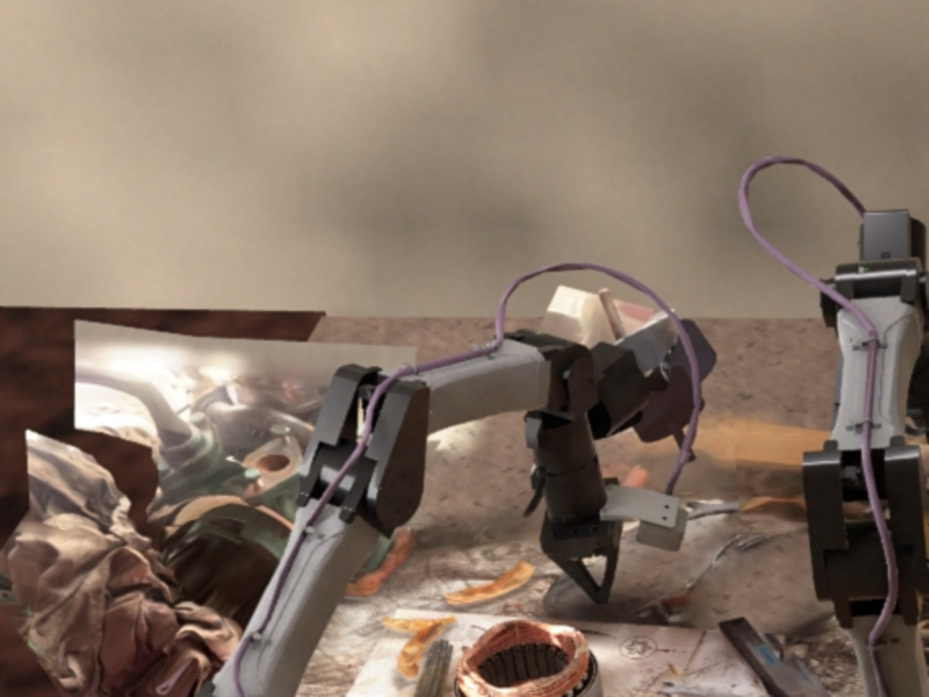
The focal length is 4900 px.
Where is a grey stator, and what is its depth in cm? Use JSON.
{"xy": [561, 696], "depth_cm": 433.1}
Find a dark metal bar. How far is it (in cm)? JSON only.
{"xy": [766, 674], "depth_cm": 437.4}
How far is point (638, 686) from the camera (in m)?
4.430
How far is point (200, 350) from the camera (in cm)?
462.8
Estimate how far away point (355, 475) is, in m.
4.234
